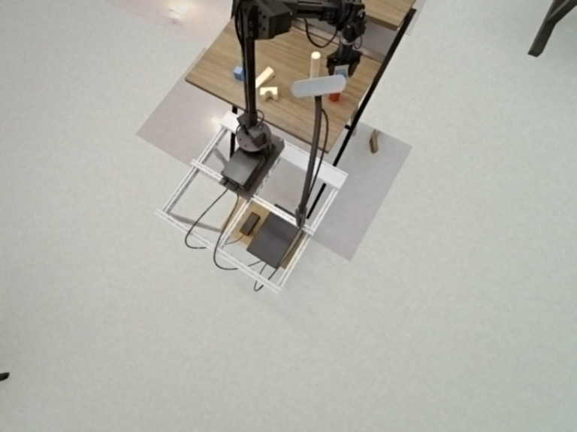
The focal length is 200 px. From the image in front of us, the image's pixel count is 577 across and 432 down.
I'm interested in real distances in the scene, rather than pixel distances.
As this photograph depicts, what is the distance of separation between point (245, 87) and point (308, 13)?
186 millimetres

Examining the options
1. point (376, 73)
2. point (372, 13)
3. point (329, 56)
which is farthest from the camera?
point (376, 73)

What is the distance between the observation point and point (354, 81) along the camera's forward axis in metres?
0.730

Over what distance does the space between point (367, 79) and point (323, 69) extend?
168 mm

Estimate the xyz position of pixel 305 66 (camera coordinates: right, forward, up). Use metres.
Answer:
(0.064, 0.755, 0.570)

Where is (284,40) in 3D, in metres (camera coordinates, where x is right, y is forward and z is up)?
(-0.016, 0.784, 0.696)

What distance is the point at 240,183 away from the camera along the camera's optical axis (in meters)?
0.606

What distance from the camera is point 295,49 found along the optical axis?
0.773m

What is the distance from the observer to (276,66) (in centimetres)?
76.2

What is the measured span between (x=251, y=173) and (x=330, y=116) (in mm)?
358

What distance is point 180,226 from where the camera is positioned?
2.191ft

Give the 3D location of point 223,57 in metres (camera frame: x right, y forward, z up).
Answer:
(-0.257, 0.784, 0.628)

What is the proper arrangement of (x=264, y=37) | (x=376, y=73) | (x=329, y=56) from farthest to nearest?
(x=376, y=73), (x=329, y=56), (x=264, y=37)

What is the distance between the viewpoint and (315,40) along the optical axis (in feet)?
2.546

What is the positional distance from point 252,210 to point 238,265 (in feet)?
2.058

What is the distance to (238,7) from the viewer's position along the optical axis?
32.2cm

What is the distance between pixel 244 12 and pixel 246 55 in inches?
2.49

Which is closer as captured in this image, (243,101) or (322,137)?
(322,137)

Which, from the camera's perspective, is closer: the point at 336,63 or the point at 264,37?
the point at 264,37

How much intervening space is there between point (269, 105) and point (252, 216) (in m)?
0.624

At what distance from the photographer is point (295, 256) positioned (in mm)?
642

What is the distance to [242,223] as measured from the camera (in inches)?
47.73

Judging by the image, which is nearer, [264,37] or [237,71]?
[264,37]
